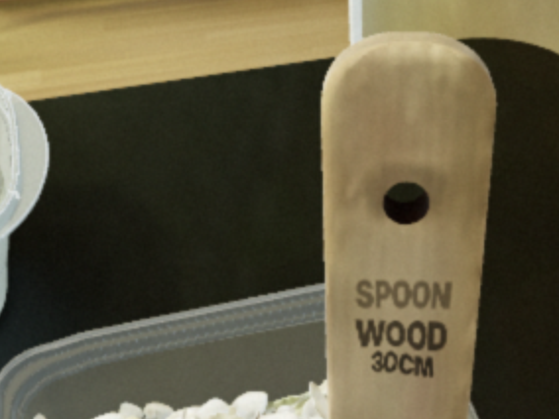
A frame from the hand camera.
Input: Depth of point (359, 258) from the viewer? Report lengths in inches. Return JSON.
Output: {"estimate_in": 5.1}
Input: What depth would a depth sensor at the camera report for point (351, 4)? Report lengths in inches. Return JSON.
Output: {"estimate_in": 57.6}
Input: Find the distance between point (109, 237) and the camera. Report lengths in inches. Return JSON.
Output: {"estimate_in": 22.4}
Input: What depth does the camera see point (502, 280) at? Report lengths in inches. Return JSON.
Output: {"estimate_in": 20.4}
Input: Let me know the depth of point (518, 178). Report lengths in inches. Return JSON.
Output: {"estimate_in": 23.0}
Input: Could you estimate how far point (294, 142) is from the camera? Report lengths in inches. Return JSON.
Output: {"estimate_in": 24.6}
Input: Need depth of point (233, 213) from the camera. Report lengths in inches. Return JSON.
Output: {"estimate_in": 22.7}
